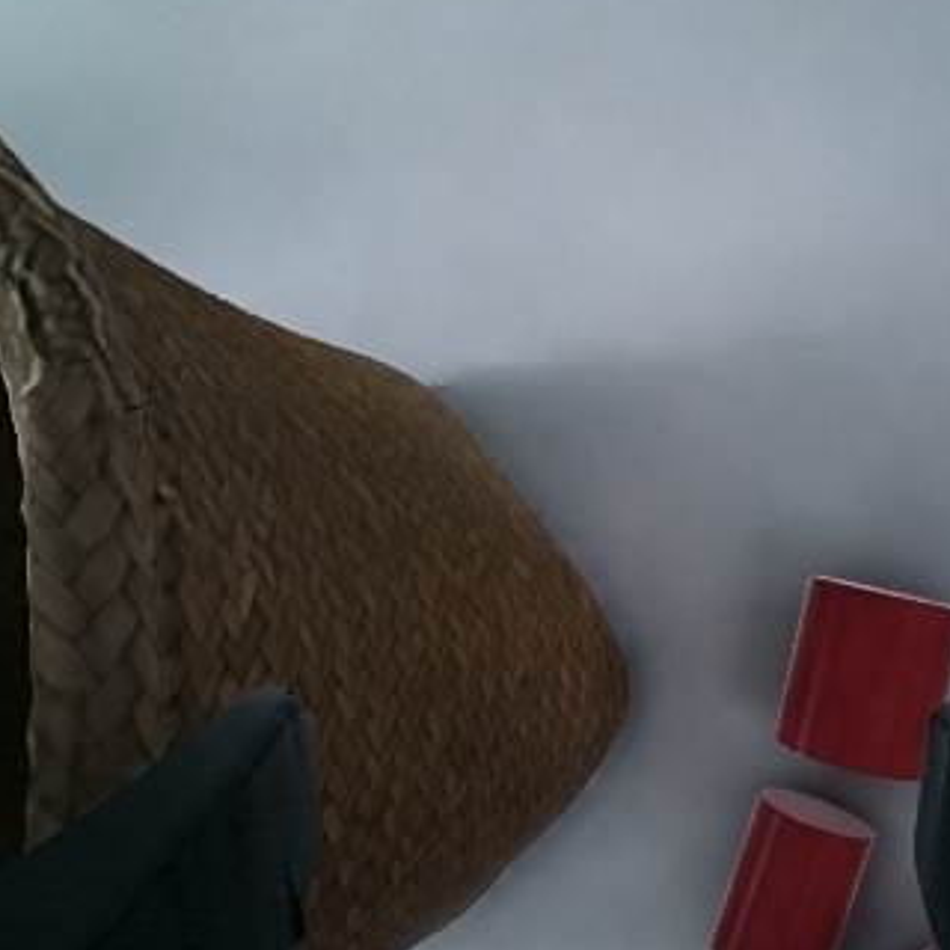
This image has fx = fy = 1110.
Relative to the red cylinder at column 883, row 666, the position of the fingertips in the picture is lower.
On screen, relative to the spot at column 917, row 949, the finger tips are higher.
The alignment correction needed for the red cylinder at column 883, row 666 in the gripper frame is 7cm right and 8cm down.
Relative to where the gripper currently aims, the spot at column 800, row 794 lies 6cm right and 14cm down.
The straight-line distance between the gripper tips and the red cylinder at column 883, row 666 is 20cm.
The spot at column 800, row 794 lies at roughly 35cm from the camera.
